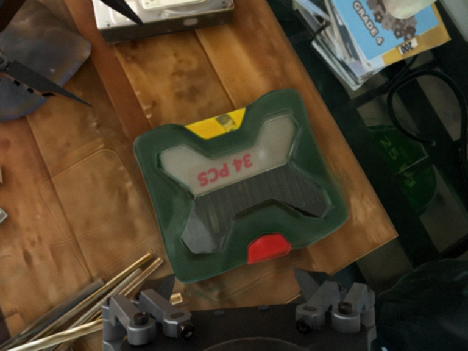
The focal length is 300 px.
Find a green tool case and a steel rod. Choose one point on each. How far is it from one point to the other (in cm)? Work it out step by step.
Green tool case: pixel (209, 224), depth ≈ 27.2 cm
Steel rod: pixel (53, 338), depth ≈ 26.6 cm
Offset across the image ≈ 17.3 cm
Depth offset = 27.2 − 26.6 = 0.6 cm
Distance = √(offset across the image² + depth offset²) = √(17.3² + 0.6²) = 17.3 cm
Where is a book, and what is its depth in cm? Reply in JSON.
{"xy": [441, 32], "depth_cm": 76.6}
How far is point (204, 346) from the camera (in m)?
0.10
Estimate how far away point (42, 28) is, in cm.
31.0
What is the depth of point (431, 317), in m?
0.51
